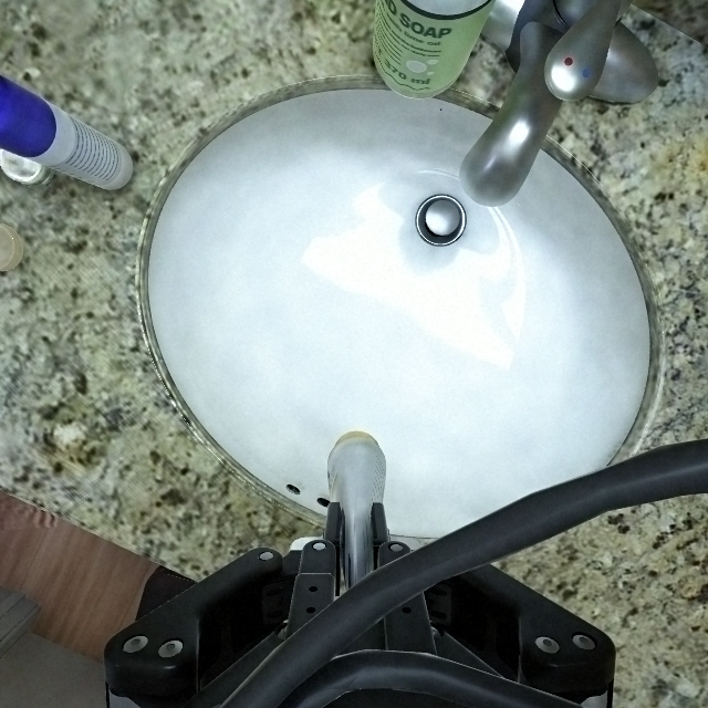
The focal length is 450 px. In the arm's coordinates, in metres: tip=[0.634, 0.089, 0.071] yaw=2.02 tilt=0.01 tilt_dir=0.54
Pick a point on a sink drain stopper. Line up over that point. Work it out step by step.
Sink drain stopper: at (440, 220)
Going straight down, the gripper lands at: (355, 449)
Error right in the picture ≈ 0.093 m
Error up in the picture ≈ 0.187 m
Picture right, in the arm's axes = (cos(yaw), sin(yaw)) = (cos(2.02), sin(2.02)) = (-0.434, 0.901)
Picture up, in the arm's axes = (-sin(yaw), cos(yaw)) = (-0.901, -0.434)
Move = error right · picture right + error up · picture up = 0.093 · (-0.434, 0.901) + 0.187 · (-0.901, -0.434) = (-0.209, 0.003) m
New position = tip + move = (0.634, 0.089) + (-0.209, 0.003) = (0.425, 0.092) m
Length of the move = √((-0.209)² + 0.003²) = 0.209 m
Lined up before moving (within 0.02 m)? 0.209 ≥ 0.02, so no
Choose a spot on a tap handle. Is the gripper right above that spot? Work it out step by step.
Tap handle: at (571, 71)
Going straight down, the gripper lands at: (355, 449)
Error right in the picture ≈ 0.103 m
Error up in the picture ≈ 0.208 m
Picture right, in the arm's axes = (cos(yaw), sin(yaw)) = (cos(2.02), sin(2.02)) = (-0.434, 0.901)
Picture up, in the arm's axes = (-sin(yaw), cos(yaw)) = (-0.901, -0.434)
Move = error right · picture right + error up · picture up = 0.103 · (-0.434, 0.901) + 0.208 · (-0.901, -0.434) = (-0.232, 0.003) m
New position = tip + move = (0.634, 0.089) + (-0.232, 0.003) = (0.402, 0.092) m
Length of the move = √((-0.232)² + 0.003²) = 0.232 m
Lined up (within 0.02 m)? 0.232 ≥ 0.02, so no
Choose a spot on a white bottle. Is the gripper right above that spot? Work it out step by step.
White bottle: at (87, 158)
Going straight down, the gripper lands at: (355, 449)
Error right in the picture ≈ -0.168 m
Error up in the picture ≈ 0.192 m
Picture right, in the arm's axes = (cos(yaw), sin(yaw)) = (cos(2.02), sin(2.02)) = (-0.434, 0.901)
Picture up, in the arm's axes = (-sin(yaw), cos(yaw)) = (-0.901, -0.434)
Move = error right · picture right + error up · picture up = -0.168 · (-0.434, 0.901) + 0.192 · (-0.901, -0.434) = (-0.100, -0.235) m
New position = tip + move = (0.634, 0.089) + (-0.100, -0.235) = (0.534, -0.146) m
Length of the move = √((-0.100)² + (-0.235)²) = 0.255 m
Lined up (within 0.02 m)? 0.255 ≥ 0.02, so no
